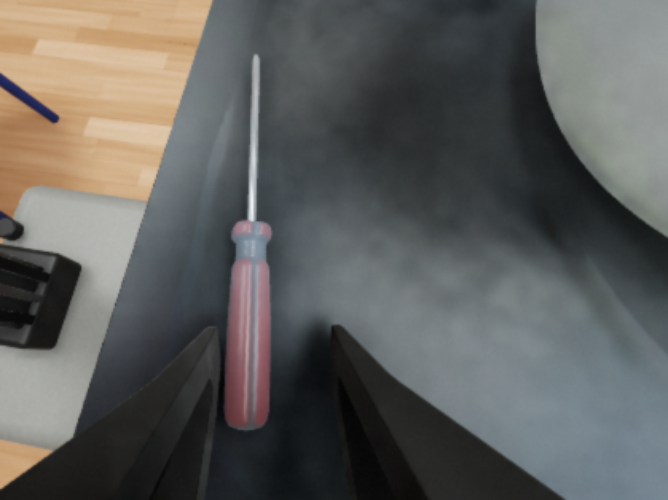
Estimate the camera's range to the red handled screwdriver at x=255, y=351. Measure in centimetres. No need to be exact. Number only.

11

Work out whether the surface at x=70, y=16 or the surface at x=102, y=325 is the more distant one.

surface at x=70, y=16

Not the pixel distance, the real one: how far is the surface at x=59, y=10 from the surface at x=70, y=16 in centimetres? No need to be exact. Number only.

5

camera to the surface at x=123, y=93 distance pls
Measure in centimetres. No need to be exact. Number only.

94

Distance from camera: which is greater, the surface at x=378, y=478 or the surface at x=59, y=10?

surface at x=59, y=10

